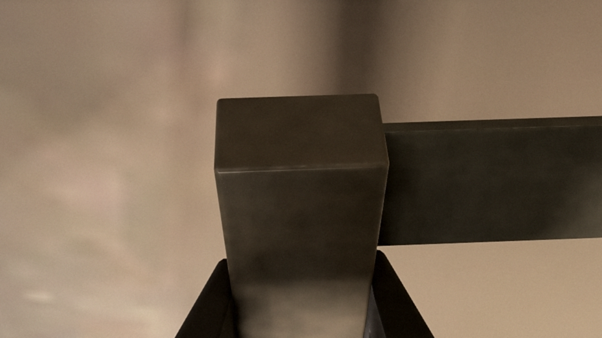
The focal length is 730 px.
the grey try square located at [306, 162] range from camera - 9.8 centimeters
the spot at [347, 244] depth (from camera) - 11.2 centimeters
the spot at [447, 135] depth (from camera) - 10.2 centimeters
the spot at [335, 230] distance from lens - 10.9 centimeters
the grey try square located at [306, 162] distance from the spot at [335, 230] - 1.6 centimeters
